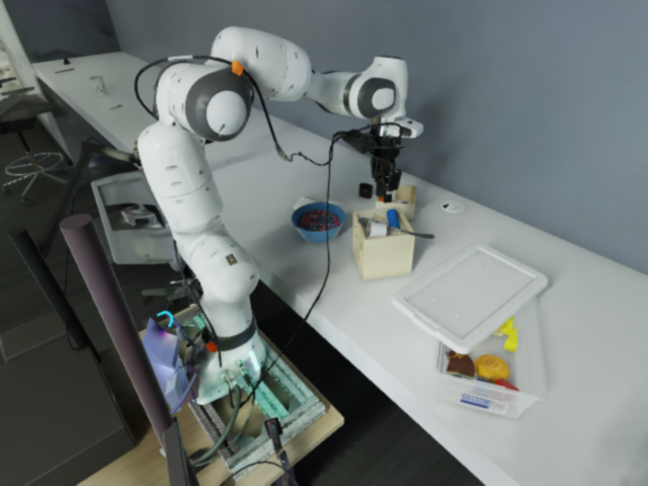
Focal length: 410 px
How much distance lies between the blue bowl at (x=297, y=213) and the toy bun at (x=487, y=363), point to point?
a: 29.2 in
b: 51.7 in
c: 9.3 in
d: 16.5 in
a
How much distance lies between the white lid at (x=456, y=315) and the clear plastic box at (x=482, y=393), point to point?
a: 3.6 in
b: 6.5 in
b
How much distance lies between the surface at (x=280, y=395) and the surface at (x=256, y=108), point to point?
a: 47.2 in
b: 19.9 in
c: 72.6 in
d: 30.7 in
c
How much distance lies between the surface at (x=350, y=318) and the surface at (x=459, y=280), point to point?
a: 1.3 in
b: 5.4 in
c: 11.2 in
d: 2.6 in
c
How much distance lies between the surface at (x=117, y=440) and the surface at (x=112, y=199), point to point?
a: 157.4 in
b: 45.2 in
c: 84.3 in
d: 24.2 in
b
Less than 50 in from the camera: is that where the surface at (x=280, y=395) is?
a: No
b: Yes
b
